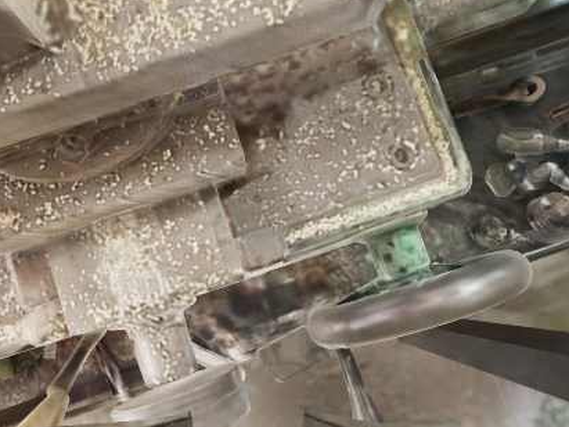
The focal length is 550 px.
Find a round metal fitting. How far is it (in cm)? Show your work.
Pixel: (483, 234)
Endpoints: (488, 216), (488, 246)
Apparent span = 246 - 216 = 30 px
Actual span: about 2.7 cm
Depth = focal length * actual span / apparent span = 550 * 2.7 / 30 = 49.5 cm
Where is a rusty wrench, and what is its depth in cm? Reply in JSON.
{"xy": [522, 89], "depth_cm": 48.7}
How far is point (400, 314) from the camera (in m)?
0.252
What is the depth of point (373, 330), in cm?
26.0
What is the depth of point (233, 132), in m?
0.216
